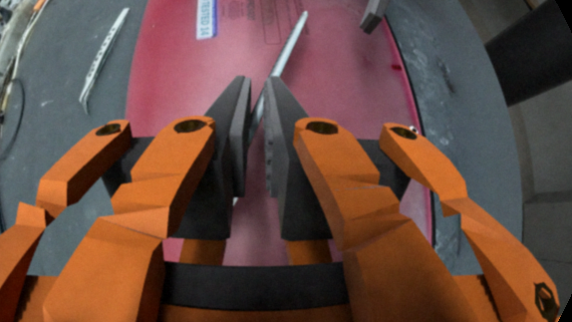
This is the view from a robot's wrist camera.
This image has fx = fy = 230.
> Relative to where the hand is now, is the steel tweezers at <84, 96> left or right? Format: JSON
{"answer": "left"}
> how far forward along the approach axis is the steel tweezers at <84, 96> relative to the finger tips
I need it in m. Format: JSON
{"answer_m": 0.051}
